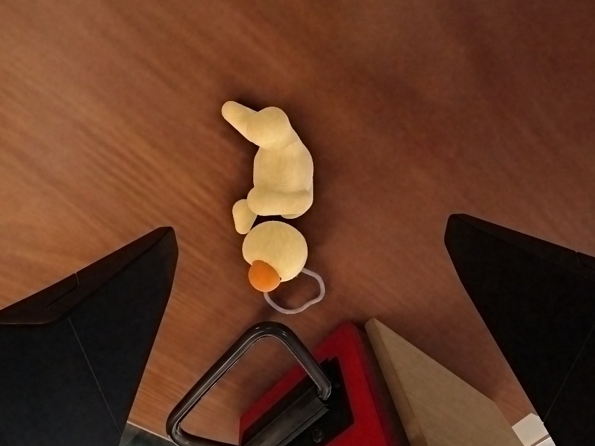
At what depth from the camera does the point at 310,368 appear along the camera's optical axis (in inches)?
7.21

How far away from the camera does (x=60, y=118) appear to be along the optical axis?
0.526 ft

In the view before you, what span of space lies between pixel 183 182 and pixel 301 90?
0.243ft

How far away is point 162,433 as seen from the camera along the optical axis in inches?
10.15

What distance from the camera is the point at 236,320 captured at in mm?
219

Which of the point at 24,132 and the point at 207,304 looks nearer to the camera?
the point at 24,132

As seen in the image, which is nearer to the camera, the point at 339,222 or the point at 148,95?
the point at 148,95

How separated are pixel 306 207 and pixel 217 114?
6.1 cm

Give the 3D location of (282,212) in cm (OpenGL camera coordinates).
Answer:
(-0.7, 0.5, -16.1)

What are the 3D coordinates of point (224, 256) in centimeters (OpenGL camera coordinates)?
(-4.2, -1.9, -19.9)

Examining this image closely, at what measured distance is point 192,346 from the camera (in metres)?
0.225

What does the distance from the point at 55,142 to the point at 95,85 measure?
1.39 inches

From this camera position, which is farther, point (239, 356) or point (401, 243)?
point (401, 243)

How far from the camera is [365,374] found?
18.8 cm

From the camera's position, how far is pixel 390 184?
7.51 inches

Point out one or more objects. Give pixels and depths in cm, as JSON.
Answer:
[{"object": "yellow plush duck", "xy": [273, 132], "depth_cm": 14.3}]

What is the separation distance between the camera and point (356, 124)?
0.176m

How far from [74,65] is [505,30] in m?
0.192
